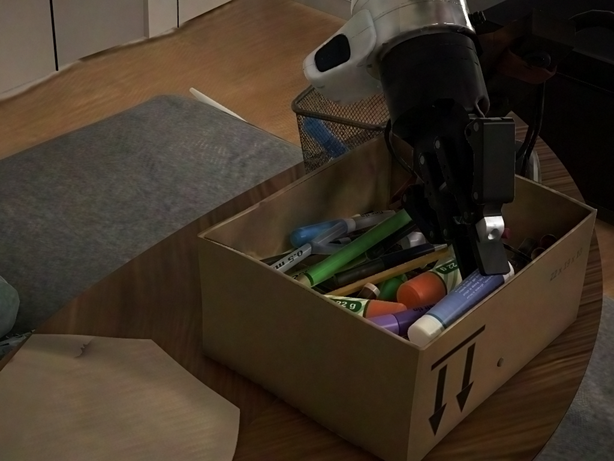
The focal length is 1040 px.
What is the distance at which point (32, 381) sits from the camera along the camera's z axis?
0.783 m

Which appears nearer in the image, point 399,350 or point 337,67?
point 399,350

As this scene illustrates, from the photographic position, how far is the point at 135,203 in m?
1.827

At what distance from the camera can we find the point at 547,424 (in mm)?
752

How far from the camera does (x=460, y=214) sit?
0.758 m

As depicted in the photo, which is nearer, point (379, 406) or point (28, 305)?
point (379, 406)

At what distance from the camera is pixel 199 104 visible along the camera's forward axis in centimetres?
220.8

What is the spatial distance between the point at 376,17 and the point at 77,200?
1156 mm

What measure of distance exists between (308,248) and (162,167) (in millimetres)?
1171

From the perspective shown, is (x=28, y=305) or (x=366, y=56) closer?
(x=366, y=56)

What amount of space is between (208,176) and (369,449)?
1248 millimetres

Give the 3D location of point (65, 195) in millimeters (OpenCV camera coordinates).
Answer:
(-426, -62, 1843)

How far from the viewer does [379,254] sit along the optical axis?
32.56 inches

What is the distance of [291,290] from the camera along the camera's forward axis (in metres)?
0.716

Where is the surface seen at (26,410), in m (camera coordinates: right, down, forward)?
(-0.204, 0.131, 0.757)

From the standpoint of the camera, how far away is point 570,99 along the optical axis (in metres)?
2.578

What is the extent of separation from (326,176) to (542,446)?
0.898ft
